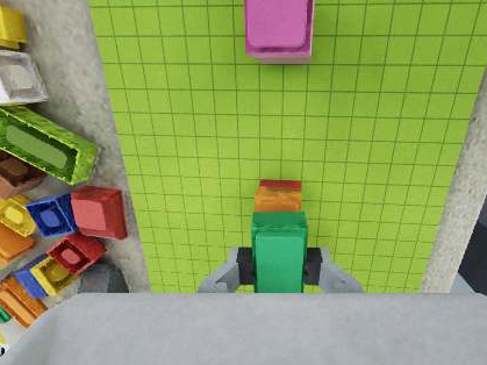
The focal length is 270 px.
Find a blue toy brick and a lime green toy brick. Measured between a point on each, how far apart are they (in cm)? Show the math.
Blue toy brick: pixel (55, 208), depth: about 23.1 cm
Lime green toy brick: pixel (34, 147), depth: about 20.4 cm
Difference across the image: about 4.6 cm
Depth difference = 23.1 - 20.4 = 2.7 cm
Total distance = sqrt(difference across the image^2 + depth difference^2) = sqrt(4.6^2 + 2.7^2) = 5.3 cm
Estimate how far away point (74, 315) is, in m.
0.110
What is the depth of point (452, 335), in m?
0.103
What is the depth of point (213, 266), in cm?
25.3
